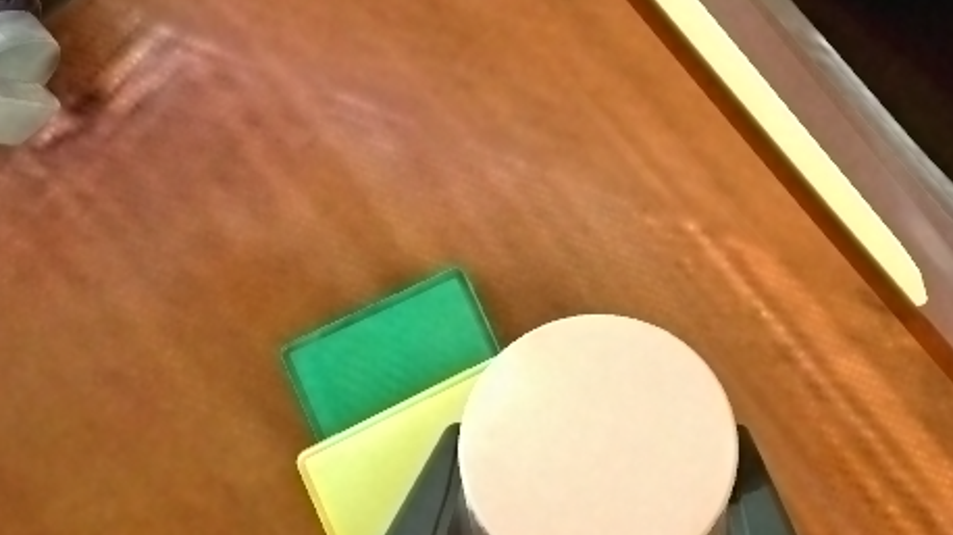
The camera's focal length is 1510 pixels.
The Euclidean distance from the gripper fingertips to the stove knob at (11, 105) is 127 mm.
